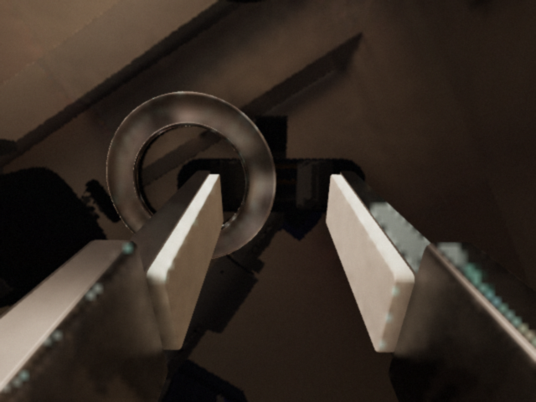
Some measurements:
I need to move sideways to line up with the grey ring, and the move is 4.0 cm left.
Relative to the jaws, the side-to-side position of pixel (532,121) is 9.7 cm right.
The sideways correction needed to align the end effector with pixel (504,227) is 9.5 cm right.
Getting the fingertips onto pixel (344,157) requires moving 2.7 cm right, 0.8 cm up and 2.1 cm forward.
Along the gripper's pointing direction, the grey ring lies ahead of the fingertips by 2.2 cm.
